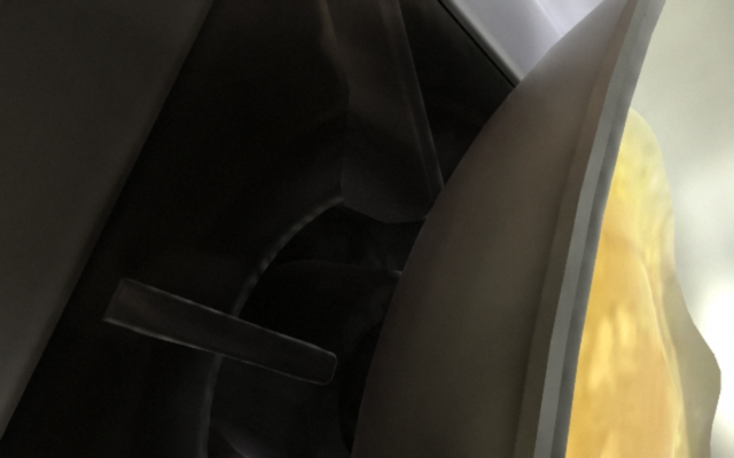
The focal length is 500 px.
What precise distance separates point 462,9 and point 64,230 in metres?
0.17

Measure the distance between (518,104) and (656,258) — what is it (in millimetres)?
176

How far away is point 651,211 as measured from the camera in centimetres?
20.9

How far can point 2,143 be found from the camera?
10.6cm

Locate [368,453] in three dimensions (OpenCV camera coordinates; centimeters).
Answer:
(0.0, 3.2, 7.1)

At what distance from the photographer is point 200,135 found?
137mm

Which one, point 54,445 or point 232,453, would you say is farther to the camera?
point 232,453

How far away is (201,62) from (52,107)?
0.04 m

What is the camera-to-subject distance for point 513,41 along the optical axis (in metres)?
0.24

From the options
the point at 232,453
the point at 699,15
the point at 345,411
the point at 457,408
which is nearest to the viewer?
the point at 457,408

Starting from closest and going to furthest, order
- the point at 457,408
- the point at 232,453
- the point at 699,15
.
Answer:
1. the point at 457,408
2. the point at 699,15
3. the point at 232,453

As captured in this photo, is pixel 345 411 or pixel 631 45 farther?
pixel 345 411

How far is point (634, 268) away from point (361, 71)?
12.0 cm

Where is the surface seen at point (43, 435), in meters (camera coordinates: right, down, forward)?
(-0.072, 0.046, 0.112)

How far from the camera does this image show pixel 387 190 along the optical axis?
7.12 inches

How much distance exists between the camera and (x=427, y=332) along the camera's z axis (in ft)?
0.21

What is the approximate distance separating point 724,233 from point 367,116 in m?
0.17

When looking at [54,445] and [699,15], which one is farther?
[699,15]

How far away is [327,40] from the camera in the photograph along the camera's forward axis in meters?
0.17

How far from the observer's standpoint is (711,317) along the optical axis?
0.772 feet

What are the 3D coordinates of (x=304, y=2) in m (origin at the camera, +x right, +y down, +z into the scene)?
(-0.020, -0.073, 0.161)

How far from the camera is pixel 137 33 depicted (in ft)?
0.41
